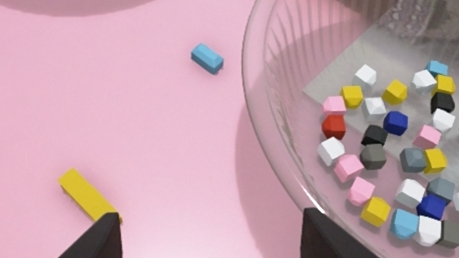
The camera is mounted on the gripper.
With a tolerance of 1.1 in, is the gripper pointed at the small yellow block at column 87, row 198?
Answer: no
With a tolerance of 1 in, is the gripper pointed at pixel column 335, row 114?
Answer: no
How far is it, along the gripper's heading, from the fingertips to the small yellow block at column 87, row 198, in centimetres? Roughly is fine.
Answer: 7
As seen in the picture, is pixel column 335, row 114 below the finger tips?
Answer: no
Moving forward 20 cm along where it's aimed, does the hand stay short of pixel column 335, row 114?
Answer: no
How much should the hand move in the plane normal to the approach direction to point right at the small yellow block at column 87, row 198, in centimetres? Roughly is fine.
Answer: left by 5; down by 4
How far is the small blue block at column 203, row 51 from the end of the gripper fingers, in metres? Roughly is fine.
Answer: 0.13
